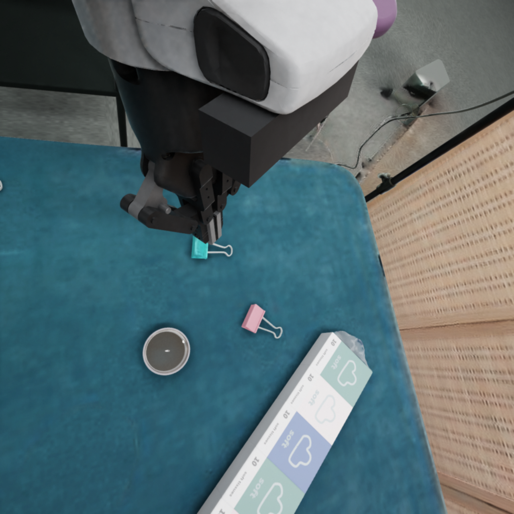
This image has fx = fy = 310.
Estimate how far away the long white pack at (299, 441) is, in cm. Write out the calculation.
True size ≈ 8.4 cm
Opposite edges: (263, 416), (324, 458)
Size in pixels = √((324 - 263)² + (458 - 416)²) = 74 px
Depth = focal length · true size / size in pixels = 310 · 8.4 / 74 = 35.2 cm
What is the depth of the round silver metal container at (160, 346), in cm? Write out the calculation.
True size ≈ 5.0 cm
Opposite edges: (150, 335), (182, 367)
Size in pixels = √((182 - 150)² + (367 - 335)²) = 45 px
Depth = focal length · true size / size in pixels = 310 · 5.0 / 45 = 34.4 cm
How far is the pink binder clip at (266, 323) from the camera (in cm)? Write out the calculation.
True size ≈ 5.5 cm
Opposite edges: (246, 314), (282, 331)
Size in pixels = √((282 - 246)² + (331 - 314)²) = 40 px
Depth = focal length · true size / size in pixels = 310 · 5.5 / 40 = 42.6 cm
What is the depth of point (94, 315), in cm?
34.7
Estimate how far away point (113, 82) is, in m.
0.813
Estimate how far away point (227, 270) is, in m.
0.416
